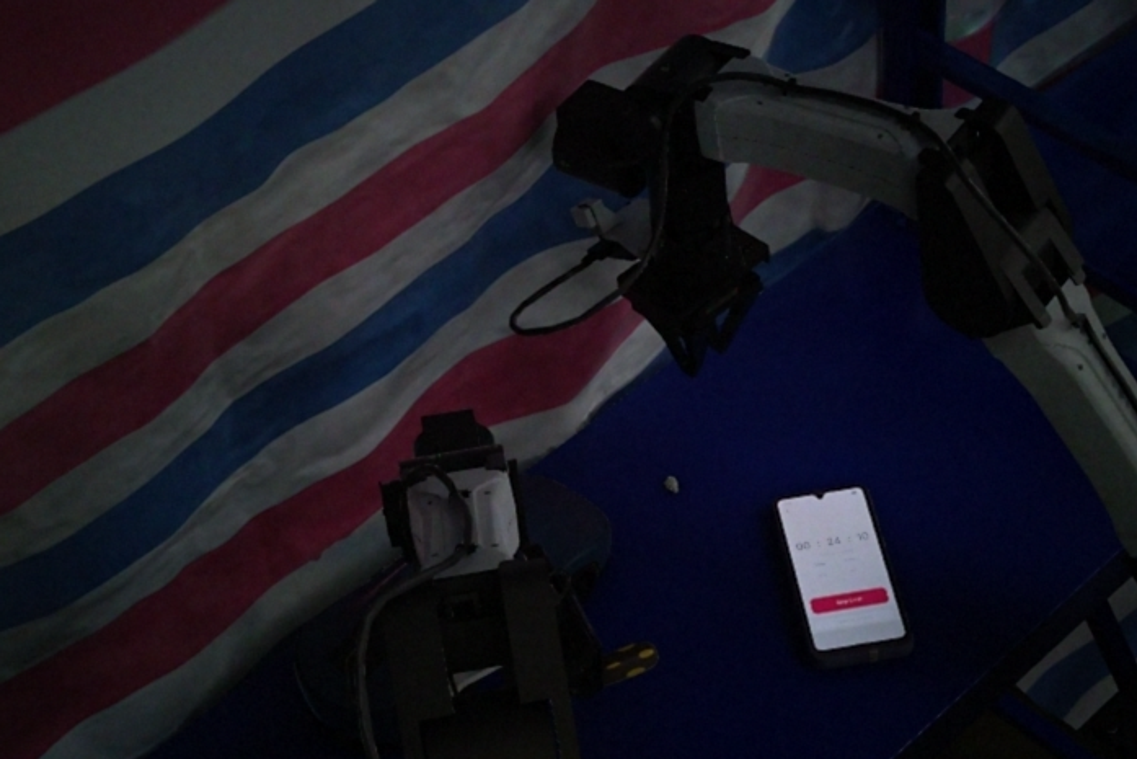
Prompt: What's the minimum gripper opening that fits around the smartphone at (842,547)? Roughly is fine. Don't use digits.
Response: Eight centimetres

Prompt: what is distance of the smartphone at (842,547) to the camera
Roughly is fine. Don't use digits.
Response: One hundred seventy-two centimetres

